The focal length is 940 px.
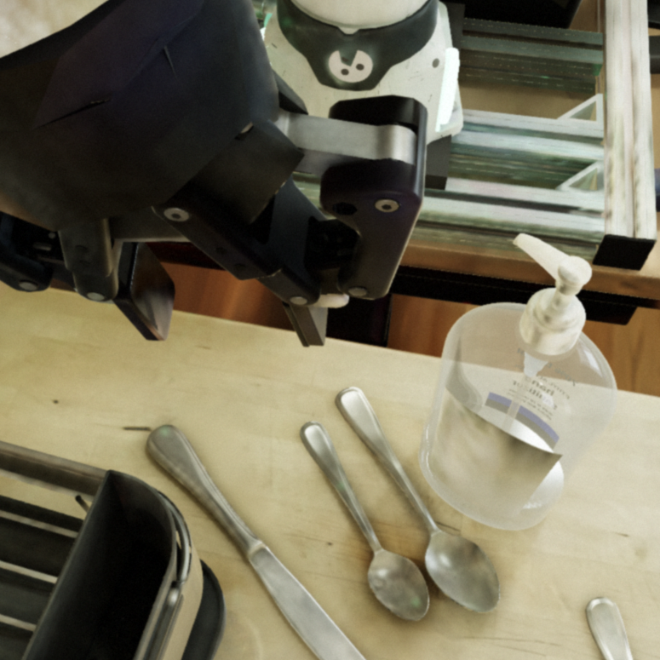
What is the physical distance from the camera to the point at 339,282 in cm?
25.4

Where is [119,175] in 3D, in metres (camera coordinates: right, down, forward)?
(-0.039, -0.029, 0.175)

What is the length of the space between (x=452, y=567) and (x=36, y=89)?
54.5cm

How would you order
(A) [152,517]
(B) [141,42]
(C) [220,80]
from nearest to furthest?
(B) [141,42], (C) [220,80], (A) [152,517]

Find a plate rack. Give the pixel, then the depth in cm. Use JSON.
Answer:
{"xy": [68, 480], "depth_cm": 58.4}

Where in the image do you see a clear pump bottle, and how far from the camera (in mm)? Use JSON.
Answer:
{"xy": [536, 416], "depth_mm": 507}

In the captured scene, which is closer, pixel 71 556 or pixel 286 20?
pixel 71 556

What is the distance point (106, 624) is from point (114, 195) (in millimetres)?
442

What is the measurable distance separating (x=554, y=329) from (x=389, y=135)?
282 millimetres

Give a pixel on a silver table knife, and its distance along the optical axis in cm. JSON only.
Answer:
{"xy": [183, 458], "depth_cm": 67.0}

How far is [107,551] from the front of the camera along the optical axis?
538mm

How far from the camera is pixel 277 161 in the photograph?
0.677 ft

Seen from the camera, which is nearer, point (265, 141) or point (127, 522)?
point (265, 141)

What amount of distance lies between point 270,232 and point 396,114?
0.048 metres

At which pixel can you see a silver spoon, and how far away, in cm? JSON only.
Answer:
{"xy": [390, 588], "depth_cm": 63.0}

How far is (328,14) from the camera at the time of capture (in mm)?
639

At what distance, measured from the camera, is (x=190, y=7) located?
15.9cm

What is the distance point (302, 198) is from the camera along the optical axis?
26.0cm

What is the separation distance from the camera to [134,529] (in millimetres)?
571

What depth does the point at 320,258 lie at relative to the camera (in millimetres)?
258

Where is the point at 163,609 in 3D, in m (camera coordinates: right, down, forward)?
(-0.089, 0.150, 0.501)
